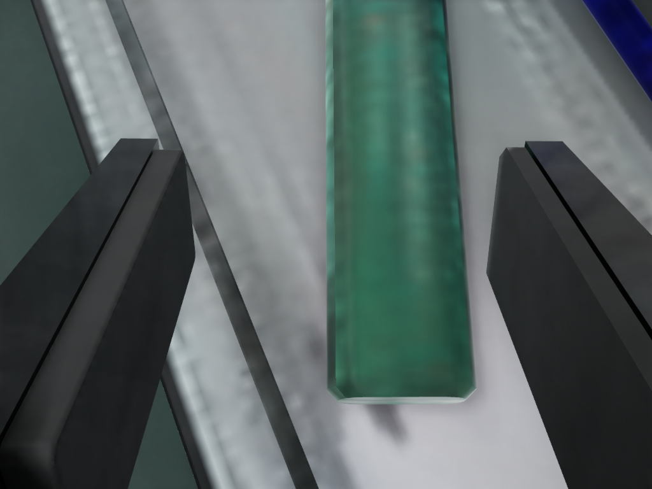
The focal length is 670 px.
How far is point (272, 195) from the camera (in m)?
0.110
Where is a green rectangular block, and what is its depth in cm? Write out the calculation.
Pixel: (375, 237)
Opposite edges: (326, 202), (462, 201)
Size in pixels = √((462 - 326)² + (202 - 201)²) = 136 px
Physical size ≈ 2.0 cm
Depth = focal length × physical size / size in pixels = 670 × 2.0 / 136 = 9.9 cm
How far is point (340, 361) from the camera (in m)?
0.091
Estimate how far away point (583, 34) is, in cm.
12.1
